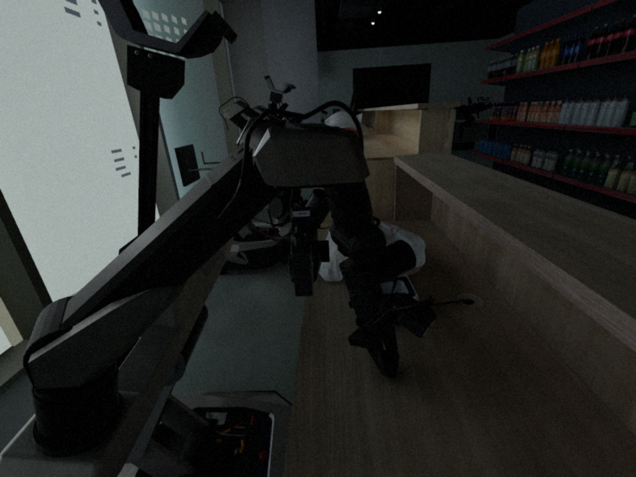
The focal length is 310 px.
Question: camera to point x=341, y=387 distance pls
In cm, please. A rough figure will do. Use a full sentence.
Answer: From where the picture was taken, point x=341, y=387 is about 53 cm away.

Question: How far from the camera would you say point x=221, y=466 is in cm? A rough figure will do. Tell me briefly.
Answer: Point x=221, y=466 appears at a camera distance of 91 cm.

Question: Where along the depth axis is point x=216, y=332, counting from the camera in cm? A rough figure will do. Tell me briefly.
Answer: Point x=216, y=332 sits 183 cm from the camera.

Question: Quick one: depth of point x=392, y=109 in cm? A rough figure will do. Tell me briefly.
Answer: Point x=392, y=109 is at a depth of 154 cm.

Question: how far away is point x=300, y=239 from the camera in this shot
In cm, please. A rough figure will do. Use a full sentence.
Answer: The estimated depth of point x=300, y=239 from the camera is 55 cm.

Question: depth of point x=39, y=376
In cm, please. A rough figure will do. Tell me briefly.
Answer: Point x=39, y=376 appears at a camera distance of 30 cm.

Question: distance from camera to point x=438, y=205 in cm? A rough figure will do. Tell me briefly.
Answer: The picture puts point x=438, y=205 at a depth of 117 cm.

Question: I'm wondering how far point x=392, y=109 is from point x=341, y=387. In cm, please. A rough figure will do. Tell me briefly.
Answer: The distance separating point x=341, y=387 and point x=392, y=109 is roughly 140 cm.

